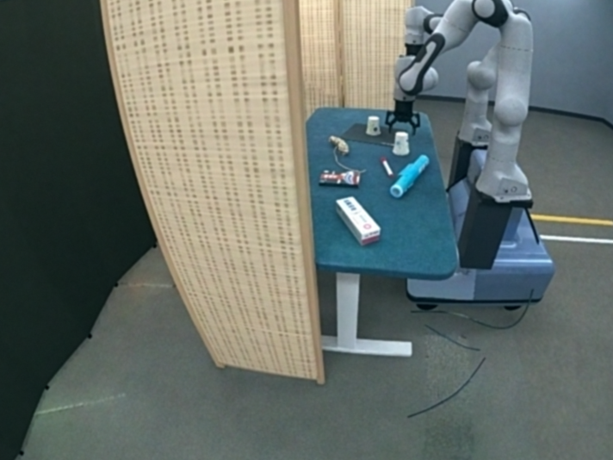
Input: For this image, determine the depth of the blue cylinder seen at (409, 172). Report lengths in cm.
Output: 117.3 cm.
Input: How far is it from the blue cylinder seen at (409, 172) over to the point at (90, 110)? Report lengths in cm.
Output: 160.0 cm.
Input: Please compare the point at (265, 22) and the point at (23, 281) and say which is nearer to the camera.
Output: The point at (265, 22).
Input: is the point at (42, 170) closer than 53 cm to the camera
Write 1 for yes and 0 for no.
Output: 0
